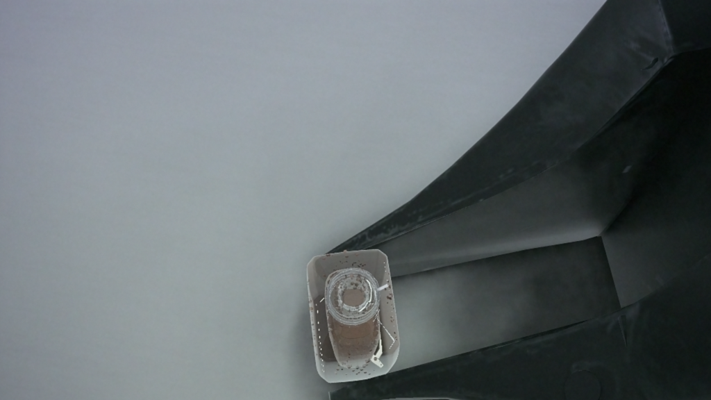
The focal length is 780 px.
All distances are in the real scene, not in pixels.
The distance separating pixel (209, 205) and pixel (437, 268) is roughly 7 cm.
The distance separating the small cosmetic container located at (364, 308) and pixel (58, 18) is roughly 15 cm.
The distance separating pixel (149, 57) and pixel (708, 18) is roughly 17 cm.
